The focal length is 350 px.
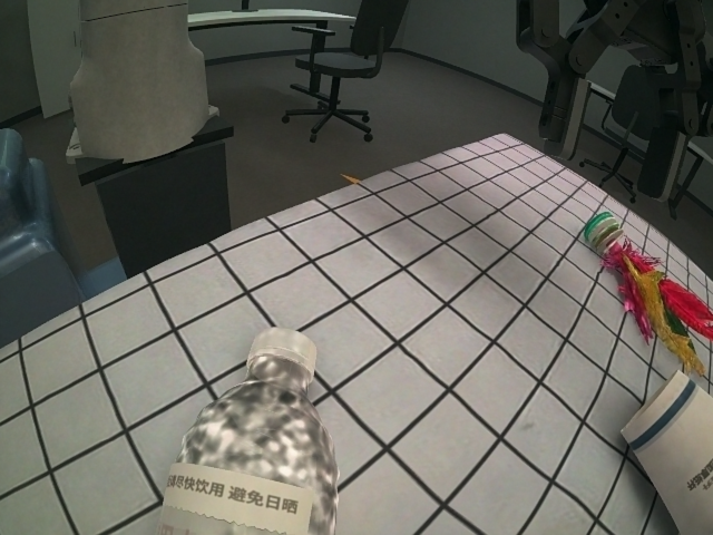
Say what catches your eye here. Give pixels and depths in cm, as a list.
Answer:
- colourful feather shuttlecock (667, 300): 21.4 cm

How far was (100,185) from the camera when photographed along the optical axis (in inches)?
10.35

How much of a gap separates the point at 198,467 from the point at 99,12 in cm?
33.8

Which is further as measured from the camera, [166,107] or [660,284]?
[166,107]

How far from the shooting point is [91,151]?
0.878 feet

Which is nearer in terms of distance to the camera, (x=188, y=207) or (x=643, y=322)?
(x=643, y=322)

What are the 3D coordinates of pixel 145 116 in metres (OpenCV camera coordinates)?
(-0.194, -0.139, 0.266)

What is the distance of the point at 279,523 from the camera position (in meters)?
0.074

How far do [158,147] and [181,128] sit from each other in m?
0.030

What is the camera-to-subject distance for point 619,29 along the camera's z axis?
0.097m

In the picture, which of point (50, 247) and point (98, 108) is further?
point (50, 247)

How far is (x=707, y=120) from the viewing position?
10.5 cm

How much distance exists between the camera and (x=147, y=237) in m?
0.335

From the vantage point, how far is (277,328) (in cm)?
13.5

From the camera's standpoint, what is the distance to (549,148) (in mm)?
142

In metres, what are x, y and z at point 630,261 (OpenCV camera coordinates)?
(0.249, -0.006, 0.256)

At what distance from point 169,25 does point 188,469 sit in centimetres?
33.5

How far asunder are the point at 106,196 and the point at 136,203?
0.113 feet
